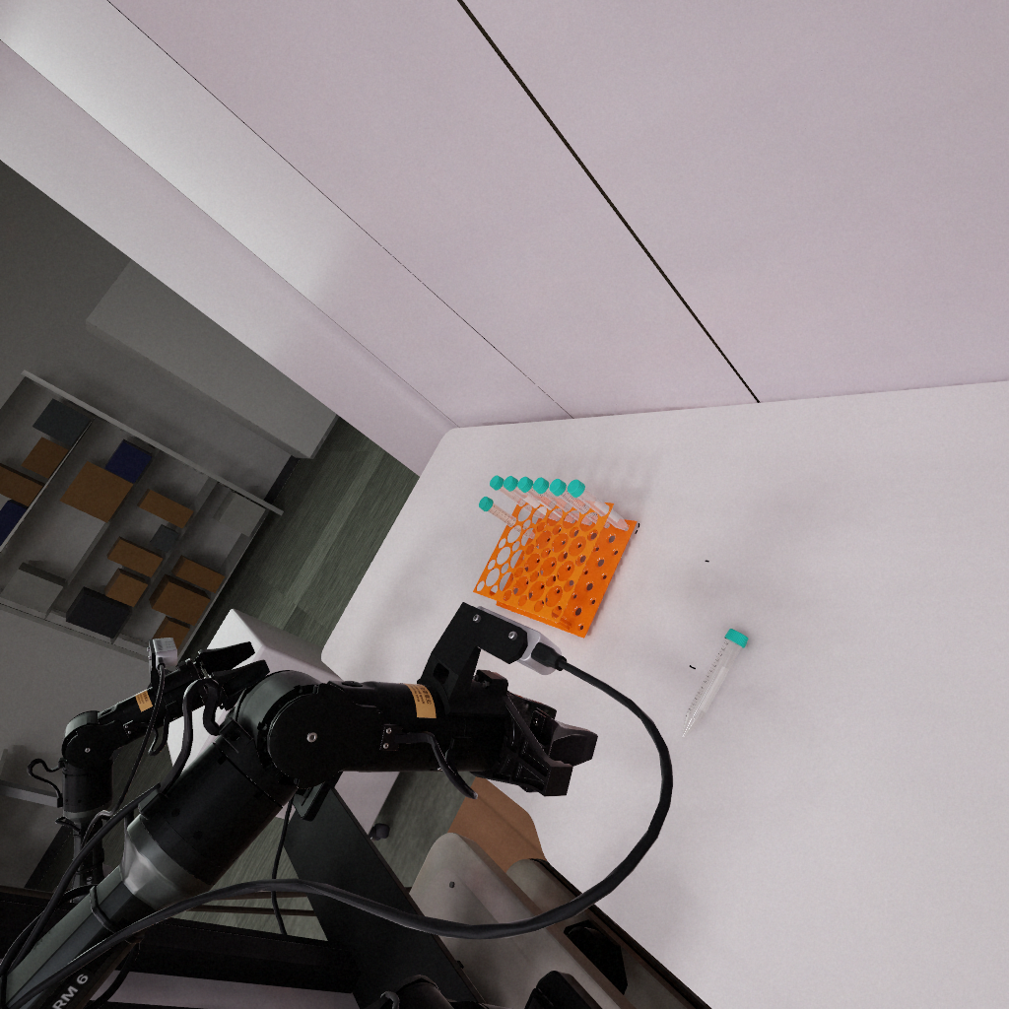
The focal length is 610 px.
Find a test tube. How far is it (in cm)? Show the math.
Location: (703, 703)
Edges: (683, 737), (734, 642)
Size in the image = sqrt((734 - 683)**2 + (737 - 642)**2) = 108 px
True size ~ 10.7 cm
Depth = focal length * true size / size in the image = 610 * 10.7 / 108 = 60.4 cm
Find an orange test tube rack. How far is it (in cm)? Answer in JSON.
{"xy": [566, 601], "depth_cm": 75.7}
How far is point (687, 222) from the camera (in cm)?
59.3
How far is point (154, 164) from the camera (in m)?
1.047
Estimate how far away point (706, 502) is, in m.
0.751
